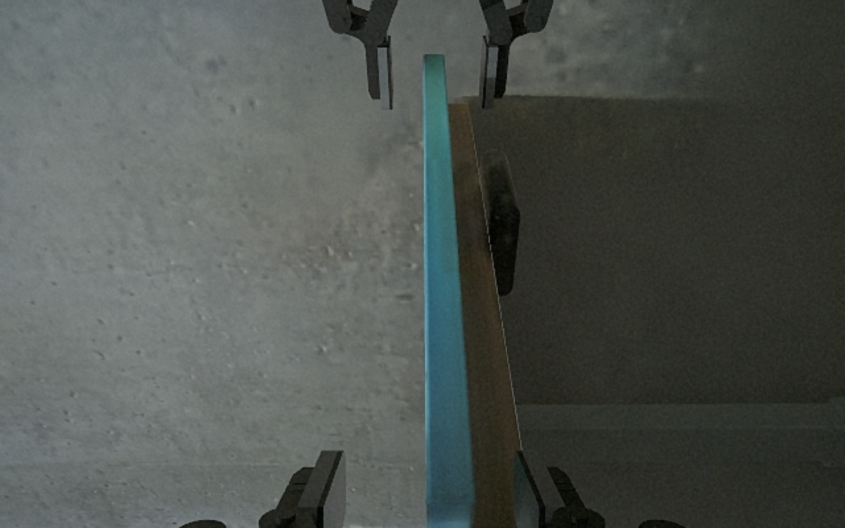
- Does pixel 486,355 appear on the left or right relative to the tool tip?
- Right
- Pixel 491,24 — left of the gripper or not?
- No
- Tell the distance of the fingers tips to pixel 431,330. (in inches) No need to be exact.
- Around 2 inches
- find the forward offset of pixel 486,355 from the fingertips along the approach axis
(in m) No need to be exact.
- Around 0.10 metres
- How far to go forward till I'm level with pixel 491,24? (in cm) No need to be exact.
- Around 16 centimetres
